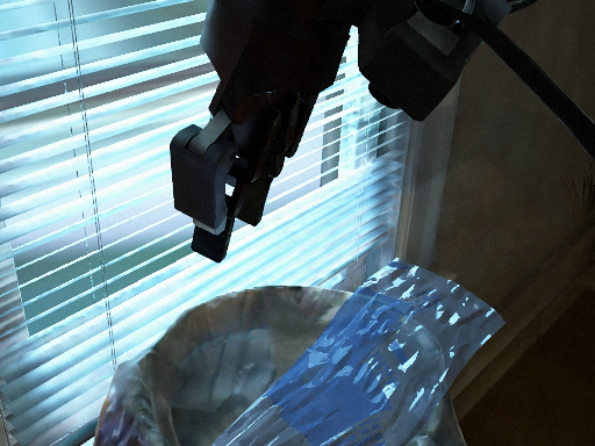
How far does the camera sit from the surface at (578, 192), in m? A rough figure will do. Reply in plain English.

Looks like 1.7 m.

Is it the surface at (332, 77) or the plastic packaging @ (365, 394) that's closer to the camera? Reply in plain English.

The surface at (332, 77) is the nearer one.

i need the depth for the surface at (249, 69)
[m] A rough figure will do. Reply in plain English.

Maybe 0.4 m.

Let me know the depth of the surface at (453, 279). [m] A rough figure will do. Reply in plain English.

I'd say 1.2 m.

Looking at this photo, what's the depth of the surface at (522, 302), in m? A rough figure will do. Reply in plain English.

Approximately 1.8 m.

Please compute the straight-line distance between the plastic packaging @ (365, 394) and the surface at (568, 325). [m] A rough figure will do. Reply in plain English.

Roughly 1.6 m in a straight line.

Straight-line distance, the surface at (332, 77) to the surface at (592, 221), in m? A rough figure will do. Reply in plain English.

roughly 1.9 m

